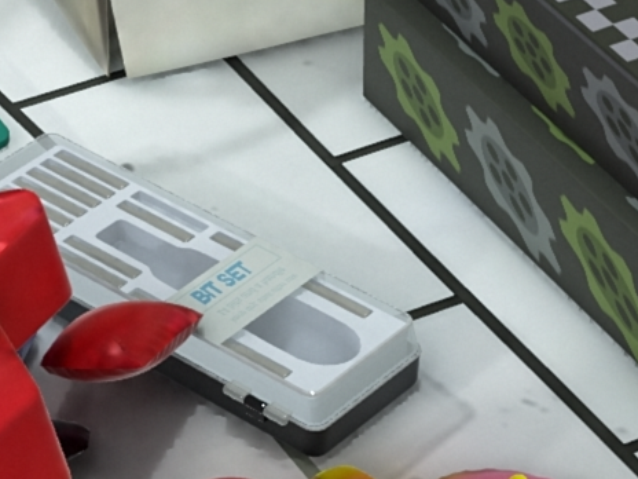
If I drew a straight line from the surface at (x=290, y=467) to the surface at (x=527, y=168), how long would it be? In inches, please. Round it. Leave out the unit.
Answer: 5
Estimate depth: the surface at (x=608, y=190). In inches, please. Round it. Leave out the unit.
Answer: 32
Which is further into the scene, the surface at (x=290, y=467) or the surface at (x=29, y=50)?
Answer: surface at (x=29, y=50)
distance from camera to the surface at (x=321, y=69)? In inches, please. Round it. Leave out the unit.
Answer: 37
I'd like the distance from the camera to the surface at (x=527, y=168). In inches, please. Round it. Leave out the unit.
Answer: 33
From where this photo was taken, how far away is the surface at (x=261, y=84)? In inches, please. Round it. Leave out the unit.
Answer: 36
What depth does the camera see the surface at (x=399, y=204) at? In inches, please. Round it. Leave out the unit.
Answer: 34
